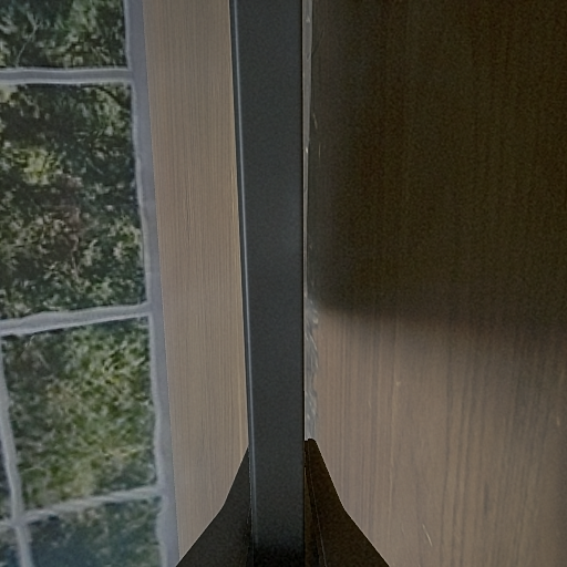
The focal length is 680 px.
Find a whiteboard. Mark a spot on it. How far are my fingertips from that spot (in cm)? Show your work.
Where the fingertips would meet: pixel (285, 458), depth ≈ 17.2 cm
Whiteboard: pixel (278, 380), depth ≈ 11.8 cm
Forward = object depth - fingertip depth = 11.8 - 17.2 = -5.4 cm
Right of the fingertips ≈ -0.1 cm
Down from the fingertips ≈ -2.8 cm
Total distance = sqrt(forward^2 + right^2 + down^2) = sqrt((-5.4)^2 + (-0.1)^2 + (-2.8)^2) = 6.1 cm
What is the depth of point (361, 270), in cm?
30.9
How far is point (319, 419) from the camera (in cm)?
37.0
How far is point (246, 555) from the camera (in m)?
0.130
